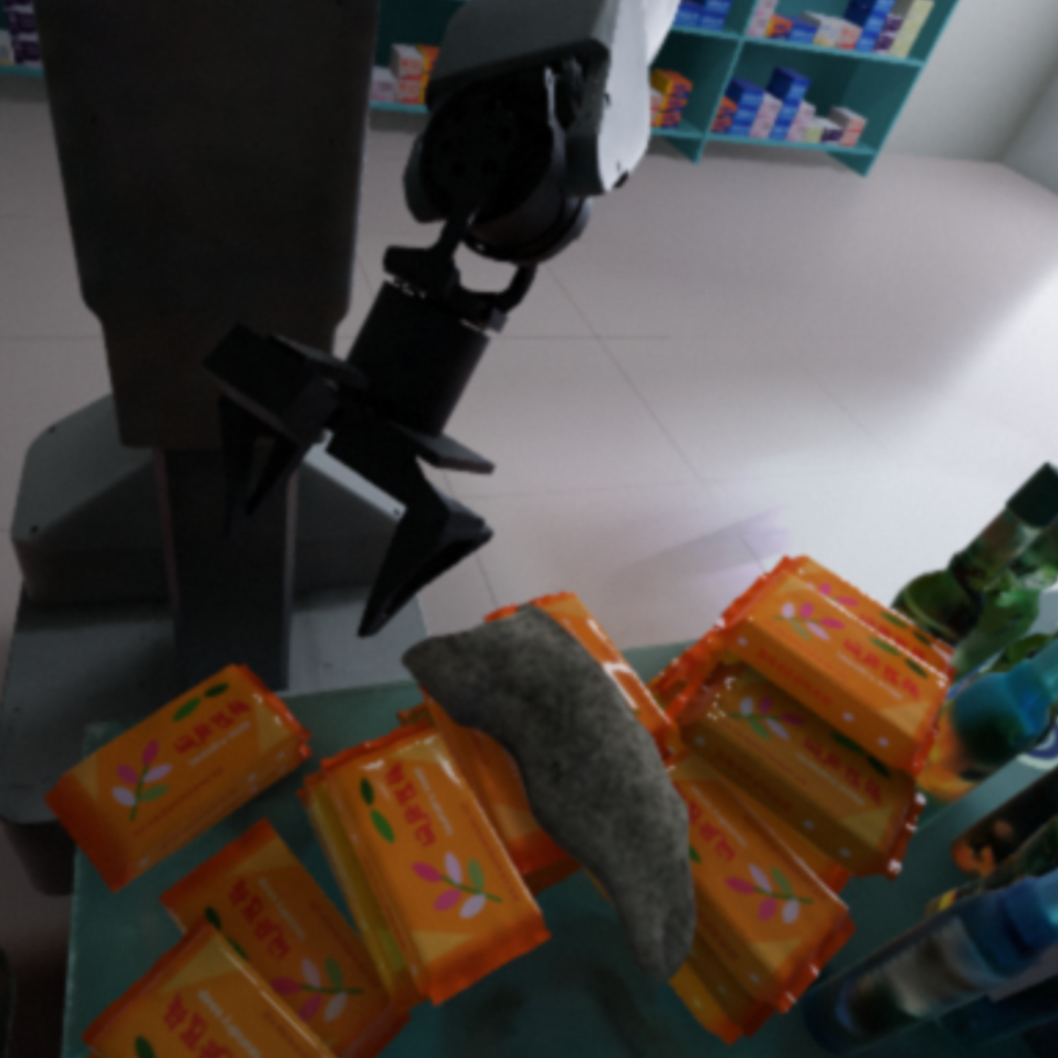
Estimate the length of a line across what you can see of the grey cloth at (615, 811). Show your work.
Real size ≈ 18.0 cm
Edges: (474, 628), (696, 915)
Size in the image = √((696 − 474)² + (915 − 628)²) = 363 px
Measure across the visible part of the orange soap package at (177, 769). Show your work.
Real size ≈ 6.7 cm
Edges: (140, 722), (214, 817)
Size in the image = √((214 − 140)² + (817 − 722)²) = 120 px
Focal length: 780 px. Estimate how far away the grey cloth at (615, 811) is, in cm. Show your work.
Distance from the camera = focal length × real size / size in the image = 780 × 18.0 / 363 = 38.7 cm
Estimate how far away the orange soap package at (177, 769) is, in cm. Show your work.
Distance from the camera = focal length × real size / size in the image = 780 × 6.7 / 120 = 43.5 cm
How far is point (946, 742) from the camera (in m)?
0.44
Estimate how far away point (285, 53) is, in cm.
45.0
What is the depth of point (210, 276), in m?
0.53
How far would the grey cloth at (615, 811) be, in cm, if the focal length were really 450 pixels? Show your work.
Distance from the camera = focal length × real size / size in the image = 450 × 18.0 / 363 = 22.3 cm
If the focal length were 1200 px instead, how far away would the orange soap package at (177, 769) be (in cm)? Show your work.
Distance from the camera = focal length × real size / size in the image = 1200 × 6.7 / 120 = 67.0 cm
